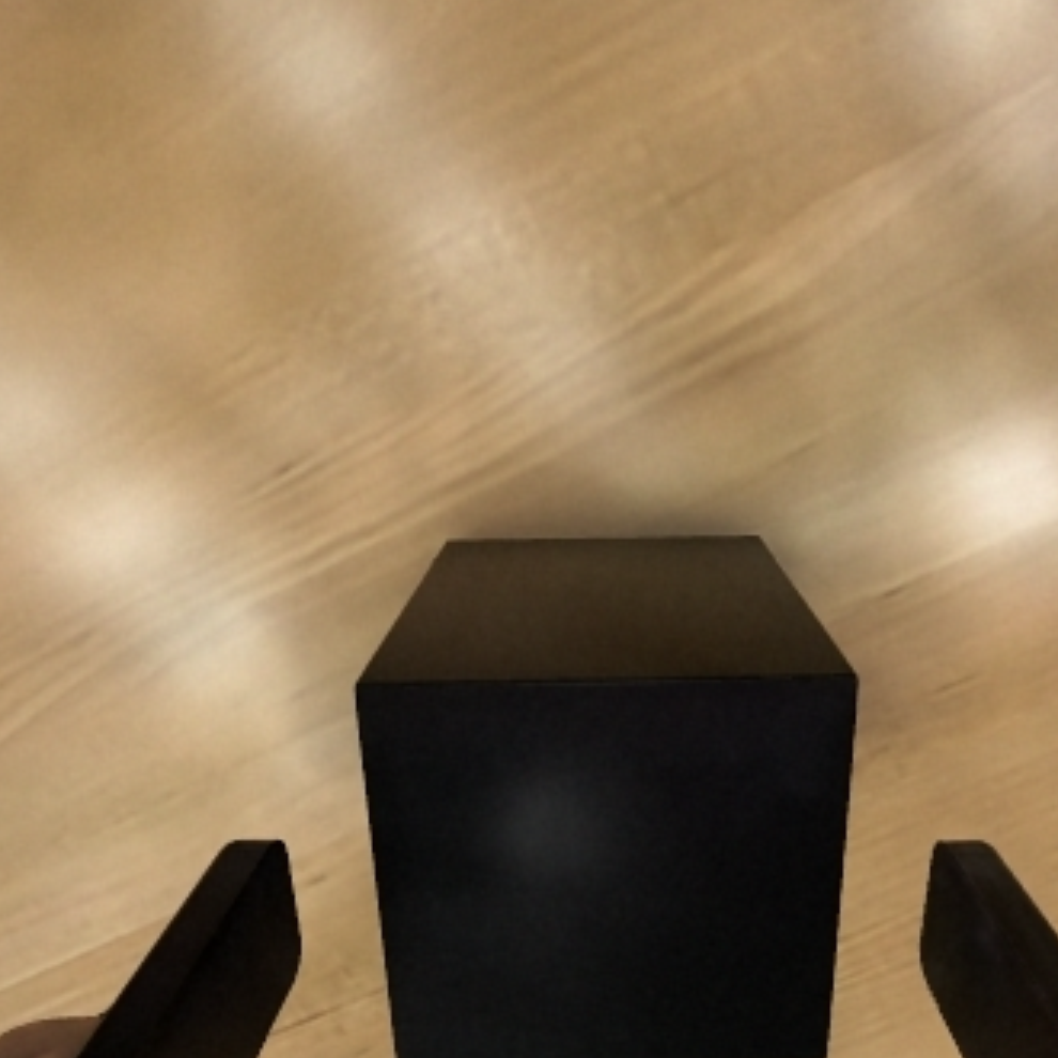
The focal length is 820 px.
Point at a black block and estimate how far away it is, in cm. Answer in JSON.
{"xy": [581, 844], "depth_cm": 11.3}
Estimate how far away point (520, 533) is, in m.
0.171
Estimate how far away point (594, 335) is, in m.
0.159
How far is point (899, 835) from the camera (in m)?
0.193
